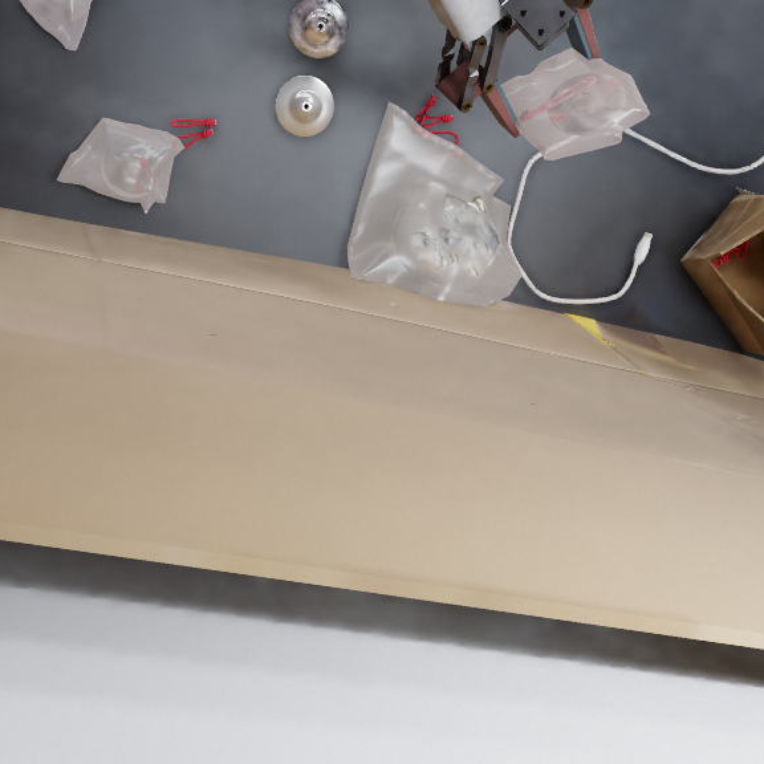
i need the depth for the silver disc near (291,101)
37.8 inches
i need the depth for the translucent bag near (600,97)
28.4 inches
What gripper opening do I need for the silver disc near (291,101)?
2.1 inches
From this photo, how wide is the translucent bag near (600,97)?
3.2 inches
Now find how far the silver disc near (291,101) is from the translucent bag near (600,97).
12.8 inches
